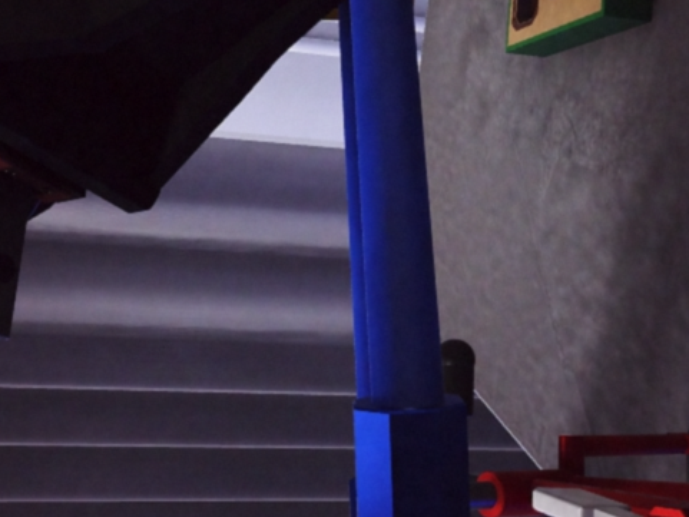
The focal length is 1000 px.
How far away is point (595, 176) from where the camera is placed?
496 millimetres

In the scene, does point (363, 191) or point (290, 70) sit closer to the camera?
point (363, 191)

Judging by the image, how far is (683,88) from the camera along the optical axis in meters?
0.422

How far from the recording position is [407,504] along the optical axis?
0.103 meters

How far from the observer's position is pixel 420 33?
1.470 metres

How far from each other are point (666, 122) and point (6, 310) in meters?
0.325

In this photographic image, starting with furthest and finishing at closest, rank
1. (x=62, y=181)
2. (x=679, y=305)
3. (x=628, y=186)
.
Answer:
(x=628, y=186)
(x=679, y=305)
(x=62, y=181)

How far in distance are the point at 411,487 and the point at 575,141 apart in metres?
0.441

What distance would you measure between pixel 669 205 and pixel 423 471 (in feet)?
1.158

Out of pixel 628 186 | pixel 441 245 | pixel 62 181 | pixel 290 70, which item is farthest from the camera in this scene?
pixel 290 70

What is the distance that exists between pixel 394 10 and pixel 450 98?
0.610 meters

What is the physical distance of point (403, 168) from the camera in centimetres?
11.5

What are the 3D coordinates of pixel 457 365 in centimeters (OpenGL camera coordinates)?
(2.8, -2.7, -24.7)

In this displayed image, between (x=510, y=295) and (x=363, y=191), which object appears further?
(x=510, y=295)

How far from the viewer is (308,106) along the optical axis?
4.800 ft

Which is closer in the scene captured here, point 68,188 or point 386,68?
point 386,68

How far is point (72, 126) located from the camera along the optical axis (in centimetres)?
19.8

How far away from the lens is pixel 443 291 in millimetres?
713

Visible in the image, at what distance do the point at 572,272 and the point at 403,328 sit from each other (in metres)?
0.422

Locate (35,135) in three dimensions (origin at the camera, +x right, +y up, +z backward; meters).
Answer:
(-0.058, 0.023, -0.188)

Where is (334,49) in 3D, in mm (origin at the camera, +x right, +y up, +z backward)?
(-14, 297, -1429)

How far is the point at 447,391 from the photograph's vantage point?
0.810 ft

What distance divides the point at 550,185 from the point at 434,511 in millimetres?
460
